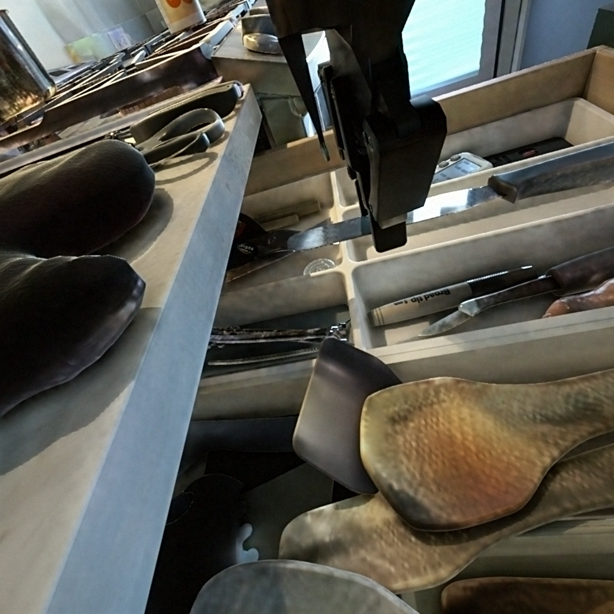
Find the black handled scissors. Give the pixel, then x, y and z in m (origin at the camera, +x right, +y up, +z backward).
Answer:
(169,137), at (-0.121, 0.149, -0.277)

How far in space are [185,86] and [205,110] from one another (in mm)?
142

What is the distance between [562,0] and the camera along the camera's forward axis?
3.905ft

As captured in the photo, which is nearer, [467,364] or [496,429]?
[496,429]

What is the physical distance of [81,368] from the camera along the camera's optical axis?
0.384 feet

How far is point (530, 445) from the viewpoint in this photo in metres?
0.15

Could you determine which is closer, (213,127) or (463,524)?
(463,524)

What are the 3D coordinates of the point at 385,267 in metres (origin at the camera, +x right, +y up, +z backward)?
(0.068, 0.035, -0.275)

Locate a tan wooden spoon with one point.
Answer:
[473, 478]

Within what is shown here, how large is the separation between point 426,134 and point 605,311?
0.543ft

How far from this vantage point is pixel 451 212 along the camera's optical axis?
0.21 metres

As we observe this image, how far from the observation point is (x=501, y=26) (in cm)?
144.6

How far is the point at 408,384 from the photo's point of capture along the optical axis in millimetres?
179

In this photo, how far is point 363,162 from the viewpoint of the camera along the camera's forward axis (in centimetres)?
16.7

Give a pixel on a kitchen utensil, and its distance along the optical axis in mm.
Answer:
[557, 278], 240 mm

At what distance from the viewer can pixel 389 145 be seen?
118mm

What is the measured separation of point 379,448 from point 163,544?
0.539 feet

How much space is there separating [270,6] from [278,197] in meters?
0.30

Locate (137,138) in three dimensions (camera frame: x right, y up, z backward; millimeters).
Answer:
(-169, 167, -312)

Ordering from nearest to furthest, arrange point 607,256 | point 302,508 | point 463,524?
point 463,524
point 302,508
point 607,256
